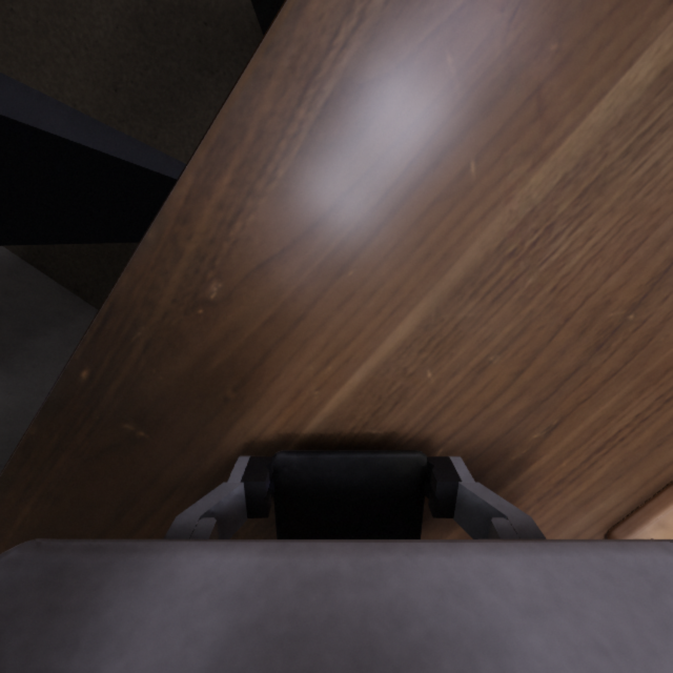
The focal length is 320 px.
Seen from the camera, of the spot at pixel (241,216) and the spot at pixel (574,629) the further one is the spot at pixel (241,216).
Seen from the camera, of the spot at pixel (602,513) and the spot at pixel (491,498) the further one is the spot at pixel (602,513).
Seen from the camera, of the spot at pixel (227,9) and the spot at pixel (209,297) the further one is the spot at pixel (227,9).
